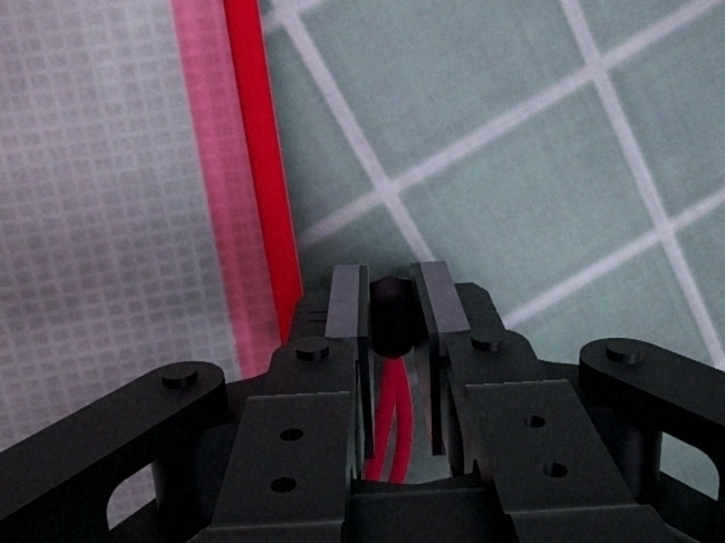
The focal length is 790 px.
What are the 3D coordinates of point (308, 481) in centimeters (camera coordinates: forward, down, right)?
(7.6, 2.0, -0.5)

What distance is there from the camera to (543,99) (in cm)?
15.5

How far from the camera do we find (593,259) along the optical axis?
0.169m

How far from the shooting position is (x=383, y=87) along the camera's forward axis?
0.150 m

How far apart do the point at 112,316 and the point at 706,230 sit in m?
0.126

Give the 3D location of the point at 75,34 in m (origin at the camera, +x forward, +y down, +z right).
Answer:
(0.134, -0.040, -0.049)

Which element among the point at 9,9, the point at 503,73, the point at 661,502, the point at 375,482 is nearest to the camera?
the point at 375,482

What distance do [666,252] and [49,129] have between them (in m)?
0.127

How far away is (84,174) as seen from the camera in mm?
142

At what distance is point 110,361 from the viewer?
0.505ft

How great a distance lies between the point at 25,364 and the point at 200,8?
75 millimetres

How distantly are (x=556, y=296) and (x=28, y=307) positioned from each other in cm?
10.7

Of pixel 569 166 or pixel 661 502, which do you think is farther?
pixel 569 166

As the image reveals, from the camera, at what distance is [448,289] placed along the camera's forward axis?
0.138 meters

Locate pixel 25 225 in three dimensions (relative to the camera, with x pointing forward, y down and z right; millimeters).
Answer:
(143, -8, -61)

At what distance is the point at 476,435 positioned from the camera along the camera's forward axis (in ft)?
0.280

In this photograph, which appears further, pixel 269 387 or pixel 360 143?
pixel 360 143

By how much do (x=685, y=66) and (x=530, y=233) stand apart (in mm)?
46

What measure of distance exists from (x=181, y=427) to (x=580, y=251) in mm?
99

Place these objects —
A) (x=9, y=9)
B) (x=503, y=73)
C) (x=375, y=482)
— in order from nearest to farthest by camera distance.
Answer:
(x=375, y=482) < (x=9, y=9) < (x=503, y=73)

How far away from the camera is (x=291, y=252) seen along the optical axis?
0.150m

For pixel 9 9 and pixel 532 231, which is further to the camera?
pixel 532 231

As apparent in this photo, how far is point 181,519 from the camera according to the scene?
11.0cm
